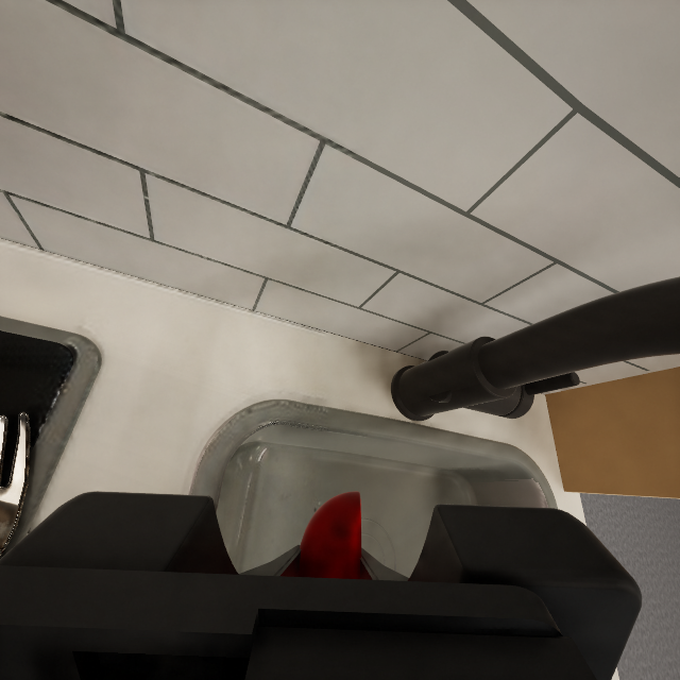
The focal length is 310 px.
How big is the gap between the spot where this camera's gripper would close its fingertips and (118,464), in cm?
9.6

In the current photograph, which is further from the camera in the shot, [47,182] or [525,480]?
[525,480]

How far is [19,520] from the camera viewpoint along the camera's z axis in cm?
10.9

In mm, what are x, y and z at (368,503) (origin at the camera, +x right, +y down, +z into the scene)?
(21, 123, 233)

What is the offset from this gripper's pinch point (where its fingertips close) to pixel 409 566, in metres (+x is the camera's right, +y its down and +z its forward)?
(0.057, 0.075, 0.096)

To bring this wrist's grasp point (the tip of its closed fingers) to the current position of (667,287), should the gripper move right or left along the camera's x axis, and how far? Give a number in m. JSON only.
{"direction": "right", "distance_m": 0.103}

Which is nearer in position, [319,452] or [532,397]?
[532,397]

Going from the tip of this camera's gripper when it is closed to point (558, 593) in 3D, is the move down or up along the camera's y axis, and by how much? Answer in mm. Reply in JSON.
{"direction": "up", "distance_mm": 66}

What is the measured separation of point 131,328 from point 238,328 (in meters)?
0.050

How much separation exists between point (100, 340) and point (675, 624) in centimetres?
199.4

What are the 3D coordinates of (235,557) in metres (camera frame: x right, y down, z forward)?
(-0.063, 0.132, 0.187)

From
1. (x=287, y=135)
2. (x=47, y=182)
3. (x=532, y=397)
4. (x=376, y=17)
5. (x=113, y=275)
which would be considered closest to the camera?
(x=376, y=17)

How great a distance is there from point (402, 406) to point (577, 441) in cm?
15.3

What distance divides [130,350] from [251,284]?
0.211 ft

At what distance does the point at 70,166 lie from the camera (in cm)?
10.2

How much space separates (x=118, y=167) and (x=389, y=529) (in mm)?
263

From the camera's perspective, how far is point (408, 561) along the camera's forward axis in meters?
0.230

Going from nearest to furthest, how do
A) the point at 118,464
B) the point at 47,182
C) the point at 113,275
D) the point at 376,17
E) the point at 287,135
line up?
the point at 376,17
the point at 287,135
the point at 47,182
the point at 118,464
the point at 113,275

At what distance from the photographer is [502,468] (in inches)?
9.14

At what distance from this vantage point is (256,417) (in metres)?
0.154

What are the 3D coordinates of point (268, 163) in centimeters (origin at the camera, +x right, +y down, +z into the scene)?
(-2.2, -5.4, 9.4)

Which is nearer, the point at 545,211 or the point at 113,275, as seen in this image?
the point at 545,211

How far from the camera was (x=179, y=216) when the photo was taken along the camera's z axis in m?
0.118

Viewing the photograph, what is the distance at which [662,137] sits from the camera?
7.8cm

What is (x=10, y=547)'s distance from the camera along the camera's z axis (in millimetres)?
106

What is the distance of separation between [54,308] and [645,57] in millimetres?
212

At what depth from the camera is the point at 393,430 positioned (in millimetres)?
184
